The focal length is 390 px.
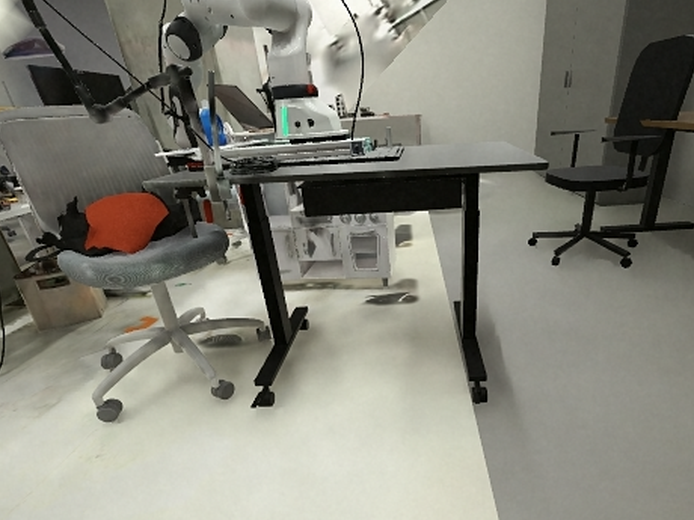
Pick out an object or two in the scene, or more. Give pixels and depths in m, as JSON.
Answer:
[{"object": "laptop", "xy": [234, 100], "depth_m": 2.014}, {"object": "red cloth", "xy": [118, 219], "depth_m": 1.368}, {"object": "toy kitchen", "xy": [374, 261], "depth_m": 2.097}]

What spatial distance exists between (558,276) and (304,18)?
67.33 inches

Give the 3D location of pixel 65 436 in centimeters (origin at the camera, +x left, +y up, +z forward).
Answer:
(92.0, -59.3, 137.2)

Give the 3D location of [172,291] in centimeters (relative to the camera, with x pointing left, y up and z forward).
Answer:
(102.6, -20.5, 249.8)

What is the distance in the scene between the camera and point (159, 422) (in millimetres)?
1368

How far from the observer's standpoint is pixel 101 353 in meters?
1.881

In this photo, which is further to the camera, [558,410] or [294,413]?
[294,413]

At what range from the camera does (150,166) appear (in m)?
1.657

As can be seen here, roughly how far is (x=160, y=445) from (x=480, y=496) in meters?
0.980

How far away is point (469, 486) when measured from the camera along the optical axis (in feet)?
3.097

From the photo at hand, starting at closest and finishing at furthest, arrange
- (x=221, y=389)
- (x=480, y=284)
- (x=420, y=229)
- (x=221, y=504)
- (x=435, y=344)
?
(x=221, y=504), (x=221, y=389), (x=435, y=344), (x=480, y=284), (x=420, y=229)

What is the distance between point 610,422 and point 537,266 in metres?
1.275

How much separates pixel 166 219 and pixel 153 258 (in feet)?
0.843

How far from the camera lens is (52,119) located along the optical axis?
5.013 ft

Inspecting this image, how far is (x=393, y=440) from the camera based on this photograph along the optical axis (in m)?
1.129

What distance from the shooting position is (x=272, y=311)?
150.5 cm

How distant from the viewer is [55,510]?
1091 mm

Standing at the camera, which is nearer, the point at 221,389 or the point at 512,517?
the point at 512,517
